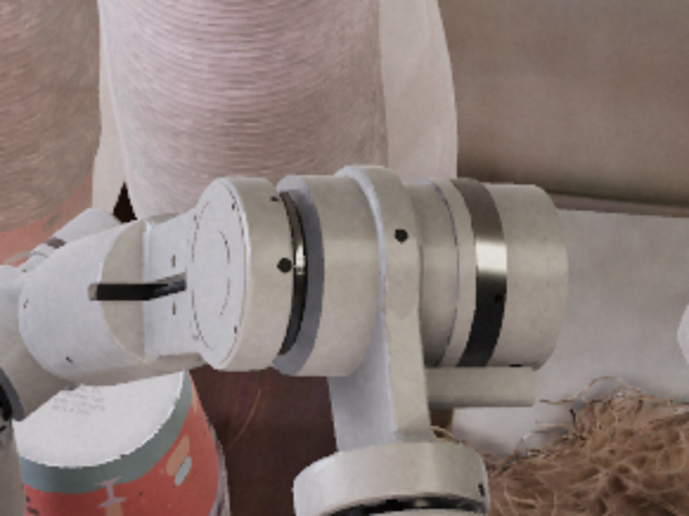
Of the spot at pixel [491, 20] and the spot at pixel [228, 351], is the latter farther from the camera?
no

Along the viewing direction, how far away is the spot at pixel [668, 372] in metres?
2.62 m

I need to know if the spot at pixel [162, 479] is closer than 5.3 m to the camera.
yes

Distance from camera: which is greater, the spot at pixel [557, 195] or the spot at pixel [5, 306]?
the spot at pixel [557, 195]

